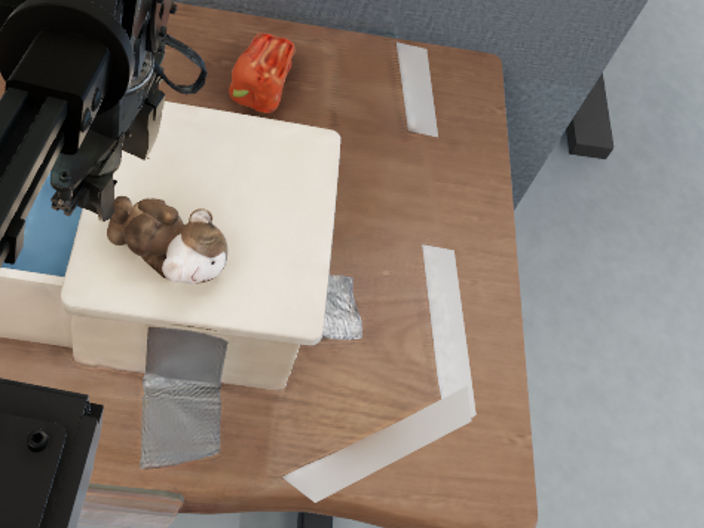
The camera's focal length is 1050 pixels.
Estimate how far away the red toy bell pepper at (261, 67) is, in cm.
84.0
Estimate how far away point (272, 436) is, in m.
0.669
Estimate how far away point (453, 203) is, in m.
0.806
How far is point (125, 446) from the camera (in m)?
0.644
